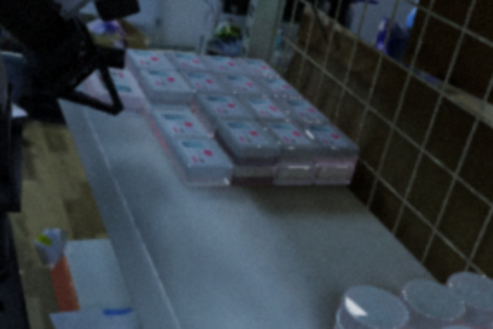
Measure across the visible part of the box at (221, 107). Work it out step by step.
Physical span ≈ 5.8 cm
Endpoints: (198, 116), (238, 101)
Span in pixels = √((238 - 198)² + (116 - 101)²) = 43 px
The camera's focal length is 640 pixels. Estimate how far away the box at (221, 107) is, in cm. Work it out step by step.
Depth = focal length · physical span / span in pixels = 640 · 5.8 / 43 = 86.3 cm
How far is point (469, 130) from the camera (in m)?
0.672
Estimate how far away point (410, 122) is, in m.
0.754
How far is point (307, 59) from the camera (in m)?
0.963
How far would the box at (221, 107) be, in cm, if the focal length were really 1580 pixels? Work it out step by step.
Depth = focal length · physical span / span in pixels = 1580 · 5.8 / 43 = 213.1 cm
